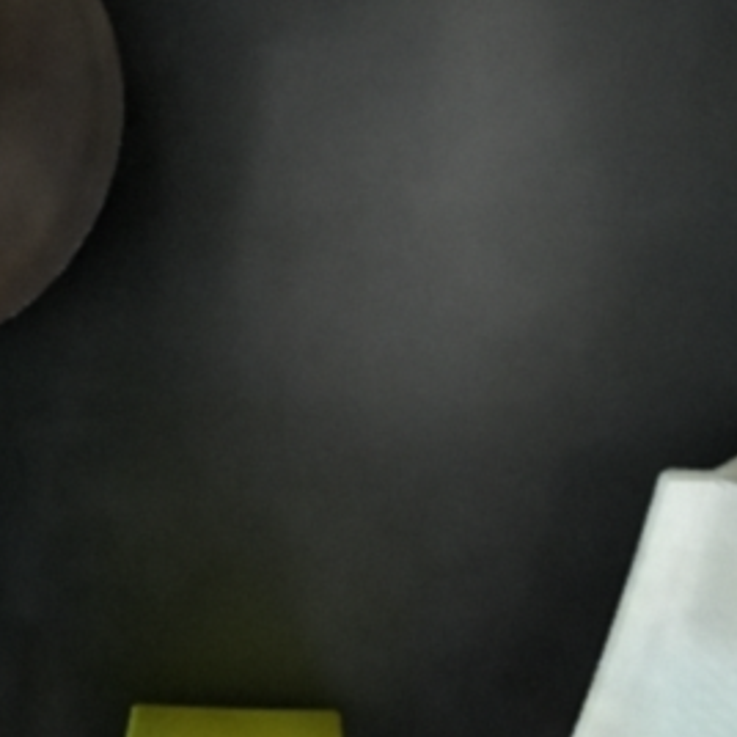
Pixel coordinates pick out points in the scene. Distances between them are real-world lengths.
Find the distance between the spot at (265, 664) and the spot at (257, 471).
3.0 cm.
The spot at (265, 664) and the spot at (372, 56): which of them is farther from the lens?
The spot at (265, 664).
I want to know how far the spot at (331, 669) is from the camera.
11.8 cm.
